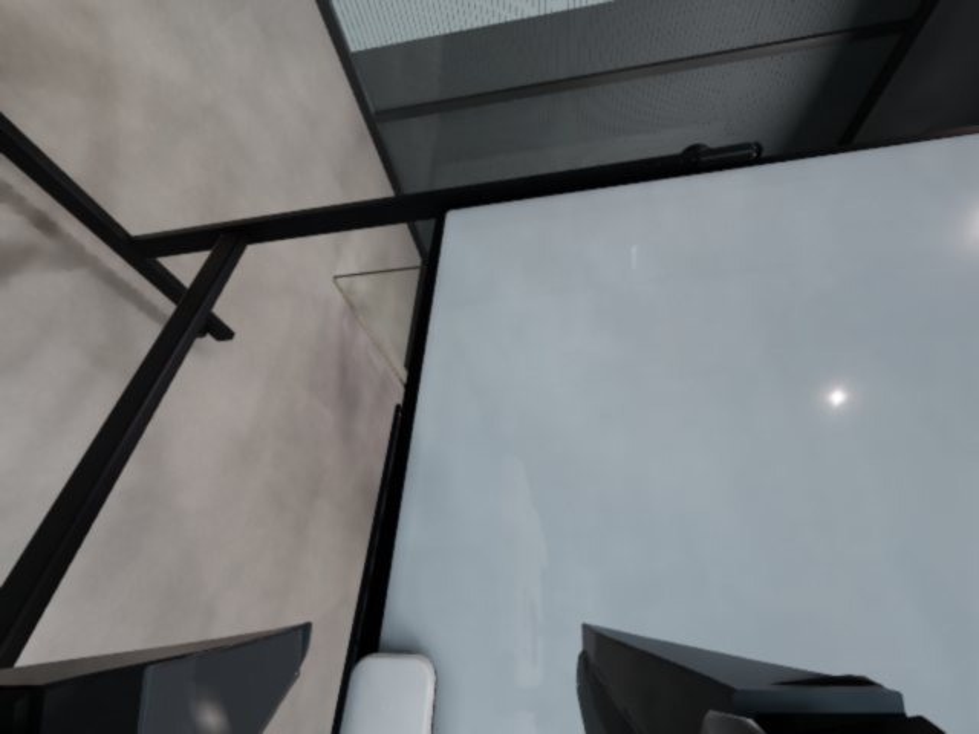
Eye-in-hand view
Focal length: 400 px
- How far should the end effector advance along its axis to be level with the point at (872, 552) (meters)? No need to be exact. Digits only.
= 0.17
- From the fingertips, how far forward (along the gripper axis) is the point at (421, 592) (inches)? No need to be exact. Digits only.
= 9
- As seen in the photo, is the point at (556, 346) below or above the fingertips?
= above
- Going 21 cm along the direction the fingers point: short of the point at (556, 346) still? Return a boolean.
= true
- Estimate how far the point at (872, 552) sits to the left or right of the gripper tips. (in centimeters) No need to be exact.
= right 29
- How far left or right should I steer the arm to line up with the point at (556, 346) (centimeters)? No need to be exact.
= right 9
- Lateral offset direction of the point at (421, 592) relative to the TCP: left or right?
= left
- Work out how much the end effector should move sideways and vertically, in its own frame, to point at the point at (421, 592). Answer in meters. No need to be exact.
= left 0.04 / down 0.07
